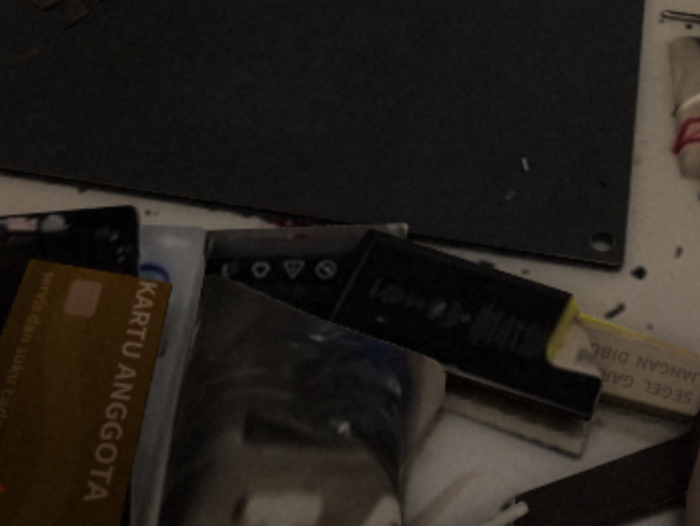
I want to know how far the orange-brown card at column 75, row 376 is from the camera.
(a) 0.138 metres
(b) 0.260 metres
(b) 0.260 metres
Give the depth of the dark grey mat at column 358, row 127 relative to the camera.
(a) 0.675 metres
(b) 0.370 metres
(b) 0.370 metres
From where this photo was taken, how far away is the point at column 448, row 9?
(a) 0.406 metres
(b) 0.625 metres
(a) 0.406 metres
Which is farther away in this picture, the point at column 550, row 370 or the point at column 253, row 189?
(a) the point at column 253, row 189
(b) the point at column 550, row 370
(a) the point at column 253, row 189
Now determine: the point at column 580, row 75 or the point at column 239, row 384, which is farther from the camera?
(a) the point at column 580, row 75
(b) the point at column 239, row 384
(a) the point at column 580, row 75
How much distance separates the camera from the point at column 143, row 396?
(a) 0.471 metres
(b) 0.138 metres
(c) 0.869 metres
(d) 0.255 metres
(d) 0.255 metres
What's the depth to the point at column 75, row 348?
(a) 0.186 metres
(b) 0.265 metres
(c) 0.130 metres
(b) 0.265 metres
